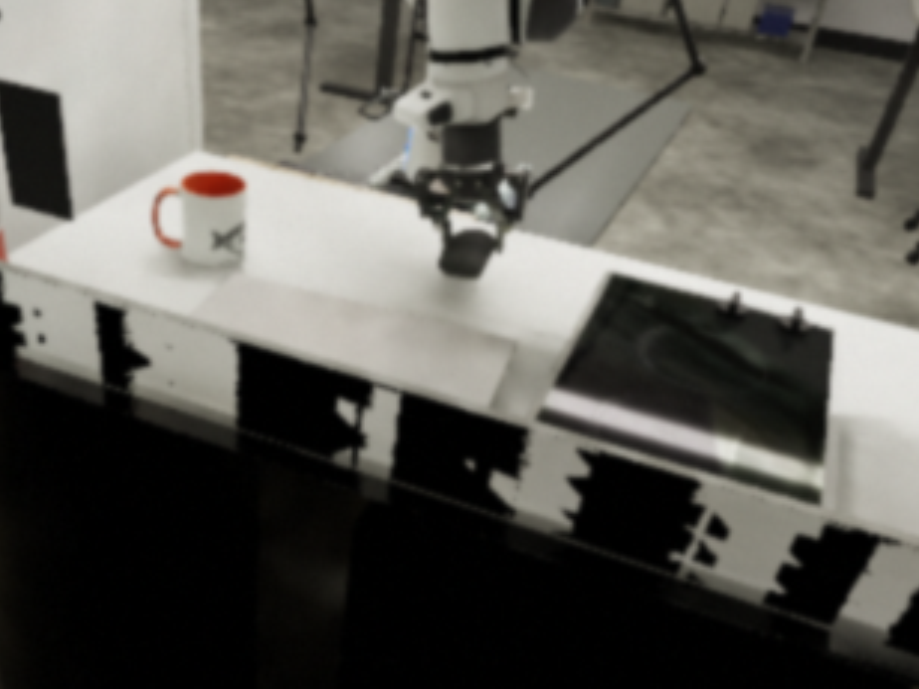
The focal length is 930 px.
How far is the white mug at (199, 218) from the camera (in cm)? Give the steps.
Real span ≈ 12.3 cm
Edge pixels: (199, 172), (199, 267)
Span in pixels = 267 − 172 = 95 px
Depth = focal length × real span ÷ span in pixels = 930 × 12.3 ÷ 95 = 120.4 cm
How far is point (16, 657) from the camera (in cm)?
140.9
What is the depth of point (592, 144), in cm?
152.5
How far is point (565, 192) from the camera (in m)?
1.86
